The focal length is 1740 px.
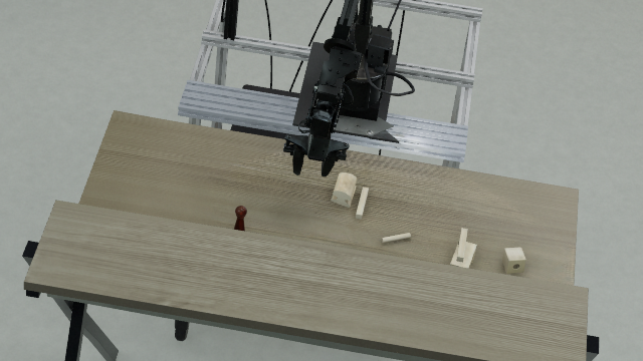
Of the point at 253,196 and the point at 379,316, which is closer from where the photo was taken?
the point at 379,316

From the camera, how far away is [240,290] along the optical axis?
2484 millimetres

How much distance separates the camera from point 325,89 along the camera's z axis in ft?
8.63

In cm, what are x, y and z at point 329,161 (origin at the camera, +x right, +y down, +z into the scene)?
(1.2, -2.9, 272.7)

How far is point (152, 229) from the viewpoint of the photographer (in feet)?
8.41

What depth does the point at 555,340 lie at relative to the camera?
2.47 meters

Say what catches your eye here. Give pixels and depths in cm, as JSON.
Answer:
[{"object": "dark red pin", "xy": [240, 220], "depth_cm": 271.9}, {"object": "wooden cube block", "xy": [513, 255], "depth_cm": 275.0}]

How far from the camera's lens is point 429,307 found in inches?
98.26

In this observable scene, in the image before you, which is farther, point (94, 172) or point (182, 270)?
point (94, 172)

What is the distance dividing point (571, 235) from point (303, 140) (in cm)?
48.0

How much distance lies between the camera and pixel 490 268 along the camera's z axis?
2766 mm

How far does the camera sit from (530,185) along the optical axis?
2931 millimetres

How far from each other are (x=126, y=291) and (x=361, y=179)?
577 millimetres

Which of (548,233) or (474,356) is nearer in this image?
(474,356)

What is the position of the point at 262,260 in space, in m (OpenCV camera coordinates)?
(-0.086, 0.116, 2.536)

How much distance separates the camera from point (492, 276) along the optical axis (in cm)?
255.8

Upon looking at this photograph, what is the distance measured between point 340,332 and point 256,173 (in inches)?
20.21

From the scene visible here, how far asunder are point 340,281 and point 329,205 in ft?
1.12
